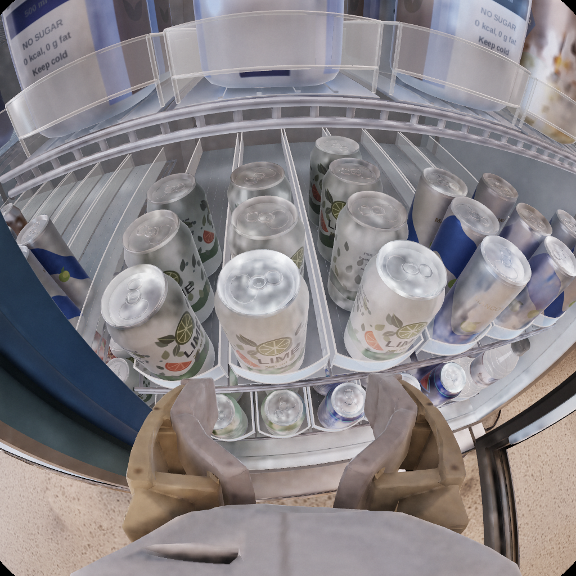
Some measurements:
Question: What distance is there between the tall can at pixel (484, 292) and the white soda can at pixel (257, 303)? Tell me briefly.
Answer: Close to 17.3 cm.

Question: In this picture, how far from the camera is the spot at (464, 193)? Tell me briefly.
Answer: Depth: 21.7 cm.

Question: For the log: distance between the spot at (95, 463) and the spot at (109, 293)? Tell me briefly.
Answer: The distance is about 17.7 cm.

Question: Quick one: depth of the tall can at pixel (484, 292)? Tell me briefly.
Answer: Its depth is about 17.6 cm.

Question: Tell me the distance between the camera and the white soda can at pixel (257, 303). Tell me briefly.
Answer: The depth is 16.6 cm.

